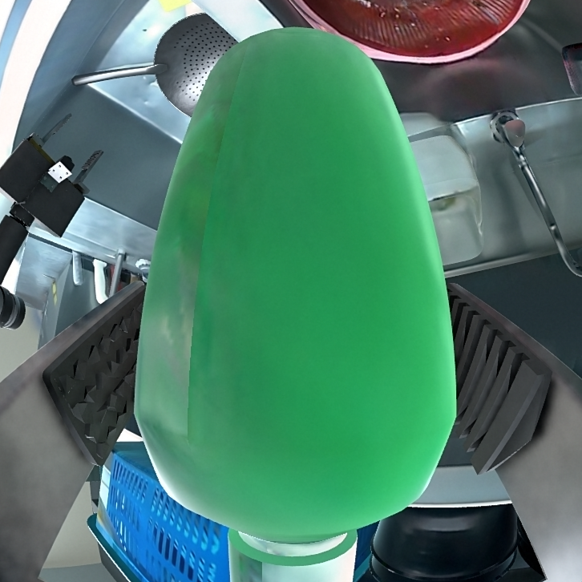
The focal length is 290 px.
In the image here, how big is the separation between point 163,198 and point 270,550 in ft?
2.483

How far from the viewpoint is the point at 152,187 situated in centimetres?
63.5

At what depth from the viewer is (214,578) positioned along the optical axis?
0.511 ft

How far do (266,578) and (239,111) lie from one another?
3.69 inches

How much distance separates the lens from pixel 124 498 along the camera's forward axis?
0.877 ft

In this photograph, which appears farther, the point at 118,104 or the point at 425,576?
the point at 118,104

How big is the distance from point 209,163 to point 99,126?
74.8cm

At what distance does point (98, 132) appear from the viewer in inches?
19.82

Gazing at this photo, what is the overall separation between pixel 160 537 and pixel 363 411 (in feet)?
1.121

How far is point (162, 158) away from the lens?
66.8 centimetres

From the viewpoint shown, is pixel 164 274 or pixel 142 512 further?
pixel 142 512

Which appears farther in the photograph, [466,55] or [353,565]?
[466,55]

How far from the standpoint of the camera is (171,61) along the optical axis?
0.456m

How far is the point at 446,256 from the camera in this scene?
43.9 centimetres

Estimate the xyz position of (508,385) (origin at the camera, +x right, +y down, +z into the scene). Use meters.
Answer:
(0.036, 0.015, 0.036)

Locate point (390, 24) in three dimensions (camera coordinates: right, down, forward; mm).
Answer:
(189, -495, 345)

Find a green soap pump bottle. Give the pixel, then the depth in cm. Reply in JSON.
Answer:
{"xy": [249, 430], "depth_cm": 2.9}

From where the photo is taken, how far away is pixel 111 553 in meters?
0.220
